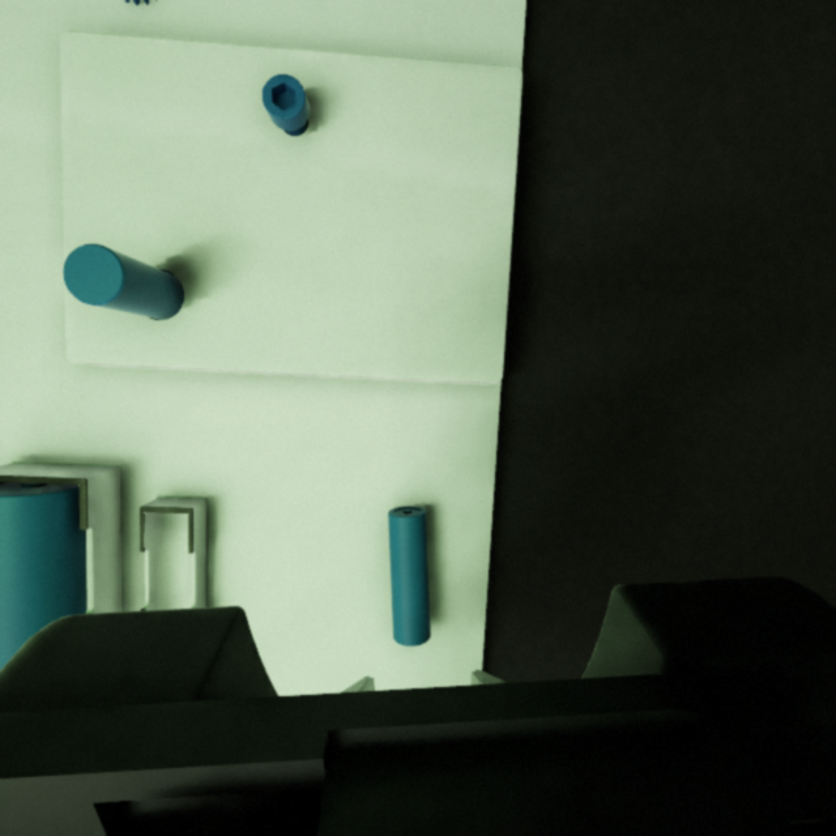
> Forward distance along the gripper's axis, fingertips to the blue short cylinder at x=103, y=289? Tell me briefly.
About 3.1 cm, forward only.
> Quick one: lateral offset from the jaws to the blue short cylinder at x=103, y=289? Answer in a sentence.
It's 8.4 cm to the left.
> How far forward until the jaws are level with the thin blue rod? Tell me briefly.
Roughly 3.5 cm.
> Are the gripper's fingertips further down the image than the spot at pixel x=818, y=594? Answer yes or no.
Yes.
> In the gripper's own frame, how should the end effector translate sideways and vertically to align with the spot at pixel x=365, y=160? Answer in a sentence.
You'd move 1.6 cm to the left and 14.8 cm up.
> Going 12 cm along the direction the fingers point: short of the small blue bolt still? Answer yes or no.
no
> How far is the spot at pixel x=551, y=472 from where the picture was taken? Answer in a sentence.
It's roughly 19.9 cm from the lens.
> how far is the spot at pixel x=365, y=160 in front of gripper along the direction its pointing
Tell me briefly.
7.8 cm or so.
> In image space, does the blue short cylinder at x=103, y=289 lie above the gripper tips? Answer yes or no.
Yes.
